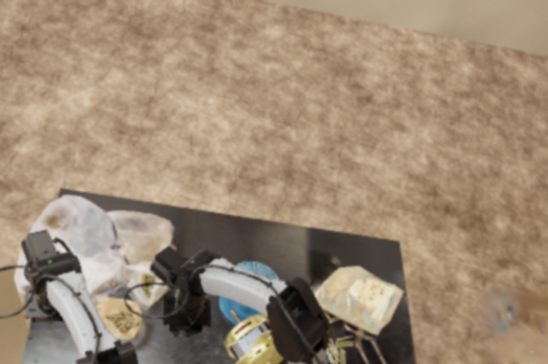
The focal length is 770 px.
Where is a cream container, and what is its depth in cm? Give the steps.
Pixel: (369, 295)
Opposite edges: (344, 321), (371, 273)
Apparent size = sqrt((371 - 344)**2 + (321 - 273)**2) = 55 px
Real size ~ 13.8 cm
Depth = focal length * real size / apparent size = 770 * 13.8 / 55 = 193.2 cm
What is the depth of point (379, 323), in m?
1.768
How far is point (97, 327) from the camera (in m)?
1.215
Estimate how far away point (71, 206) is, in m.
1.796
